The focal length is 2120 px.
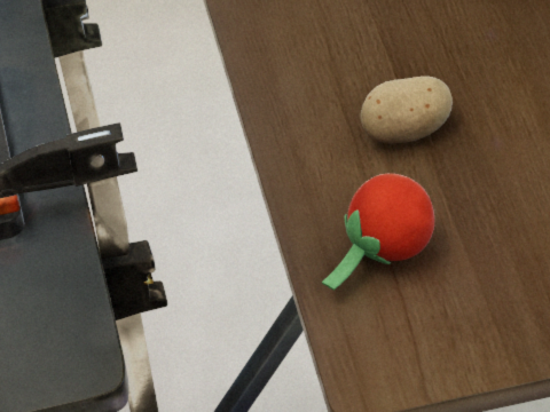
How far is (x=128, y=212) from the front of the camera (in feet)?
7.941

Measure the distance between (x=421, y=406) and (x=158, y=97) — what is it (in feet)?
4.689

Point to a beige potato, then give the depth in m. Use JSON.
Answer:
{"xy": [392, 118], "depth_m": 1.339}

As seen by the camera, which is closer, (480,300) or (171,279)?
(480,300)

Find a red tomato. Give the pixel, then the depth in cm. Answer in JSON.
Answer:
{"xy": [397, 228], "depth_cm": 124.0}

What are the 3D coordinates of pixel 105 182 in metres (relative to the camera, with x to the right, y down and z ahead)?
(-0.099, -0.014, 1.242)

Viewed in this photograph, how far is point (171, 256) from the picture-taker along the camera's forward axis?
2.356m

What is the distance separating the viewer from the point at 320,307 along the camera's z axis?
1.252 metres

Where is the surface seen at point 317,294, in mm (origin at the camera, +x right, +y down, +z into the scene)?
(25, 53, 1260)

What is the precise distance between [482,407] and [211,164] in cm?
130.0

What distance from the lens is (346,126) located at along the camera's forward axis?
1378 millimetres

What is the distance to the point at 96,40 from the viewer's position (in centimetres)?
148.5

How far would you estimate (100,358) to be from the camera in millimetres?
1151

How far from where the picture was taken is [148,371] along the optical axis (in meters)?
1.342

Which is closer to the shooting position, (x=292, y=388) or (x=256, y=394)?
(x=256, y=394)

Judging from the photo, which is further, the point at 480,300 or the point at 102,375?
the point at 480,300

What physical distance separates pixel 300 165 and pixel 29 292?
23.3 centimetres

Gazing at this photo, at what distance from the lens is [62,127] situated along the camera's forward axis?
1.305 m

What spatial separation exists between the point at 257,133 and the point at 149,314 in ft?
3.057
